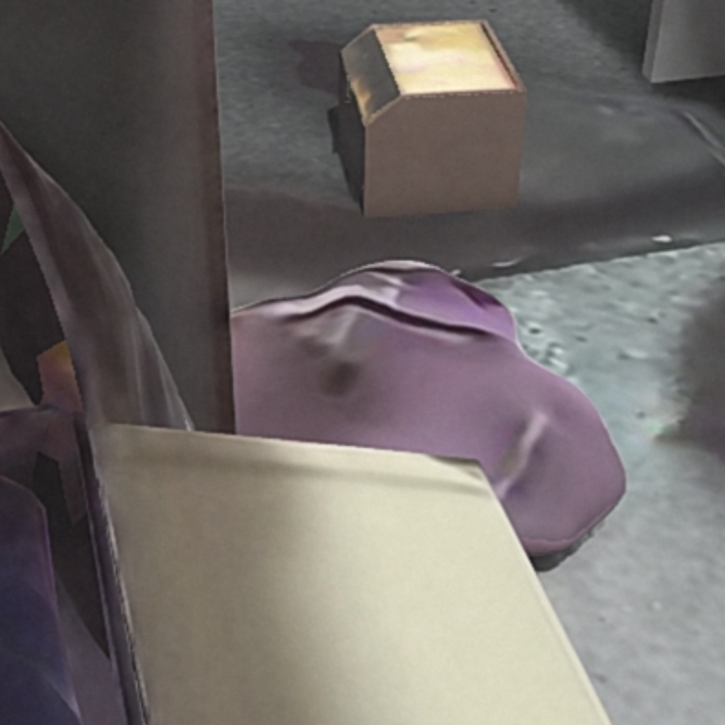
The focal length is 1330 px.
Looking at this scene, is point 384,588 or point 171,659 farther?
point 384,588

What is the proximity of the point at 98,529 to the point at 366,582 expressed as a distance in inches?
2.30

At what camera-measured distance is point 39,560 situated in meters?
0.280

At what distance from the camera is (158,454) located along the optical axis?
297 millimetres

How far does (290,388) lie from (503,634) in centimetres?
32.7

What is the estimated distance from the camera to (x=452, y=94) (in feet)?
2.660

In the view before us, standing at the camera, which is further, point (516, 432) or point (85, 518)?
point (516, 432)

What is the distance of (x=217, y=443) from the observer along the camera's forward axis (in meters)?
0.308

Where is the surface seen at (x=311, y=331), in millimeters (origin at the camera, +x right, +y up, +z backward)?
(-25, 15, -637)

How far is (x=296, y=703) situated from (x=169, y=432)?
0.080 m

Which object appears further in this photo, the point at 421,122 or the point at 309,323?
the point at 421,122

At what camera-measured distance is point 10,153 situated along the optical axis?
30.7 cm

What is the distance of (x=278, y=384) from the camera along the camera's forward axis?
1.994ft

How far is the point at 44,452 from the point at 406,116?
1.806 ft

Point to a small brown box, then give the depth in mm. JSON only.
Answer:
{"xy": [465, 155], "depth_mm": 837}

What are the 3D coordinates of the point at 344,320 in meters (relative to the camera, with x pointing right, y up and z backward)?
(-0.009, 0.020, -0.632)

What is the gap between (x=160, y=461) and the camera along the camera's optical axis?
0.967 ft

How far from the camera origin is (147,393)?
0.347 metres
